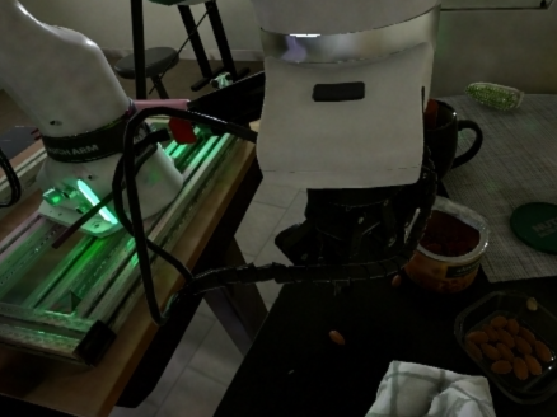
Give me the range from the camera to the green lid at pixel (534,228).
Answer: Approximately 37.6 centimeters.
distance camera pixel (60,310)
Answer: Approximately 42.9 centimeters.
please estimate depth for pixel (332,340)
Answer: Approximately 34.7 centimeters.
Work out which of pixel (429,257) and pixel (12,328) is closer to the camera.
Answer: Pixel (429,257).
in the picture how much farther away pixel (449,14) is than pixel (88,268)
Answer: Approximately 15.3 centimeters.
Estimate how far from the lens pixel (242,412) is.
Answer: Approximately 31.9 centimeters.
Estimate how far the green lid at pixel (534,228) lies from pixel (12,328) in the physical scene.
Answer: Approximately 63.6 centimeters.
